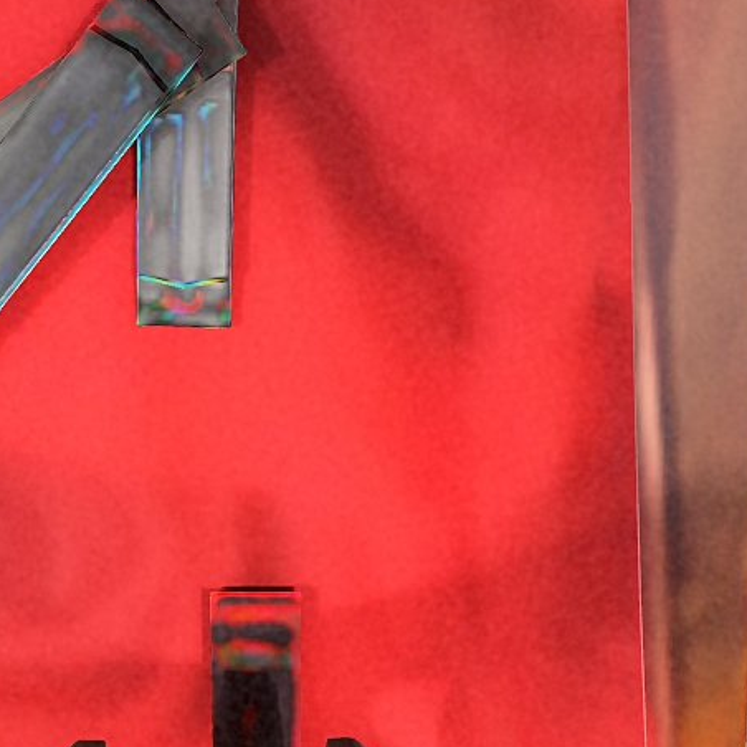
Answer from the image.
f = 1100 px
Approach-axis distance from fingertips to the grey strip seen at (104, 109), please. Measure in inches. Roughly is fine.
Around 1 in
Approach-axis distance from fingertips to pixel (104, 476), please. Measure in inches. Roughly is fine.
Around 1 in
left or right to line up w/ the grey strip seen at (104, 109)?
Left
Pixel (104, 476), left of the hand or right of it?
Left
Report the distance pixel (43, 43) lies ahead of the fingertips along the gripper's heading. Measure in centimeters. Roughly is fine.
Around 4 cm
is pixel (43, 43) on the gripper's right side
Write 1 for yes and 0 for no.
0
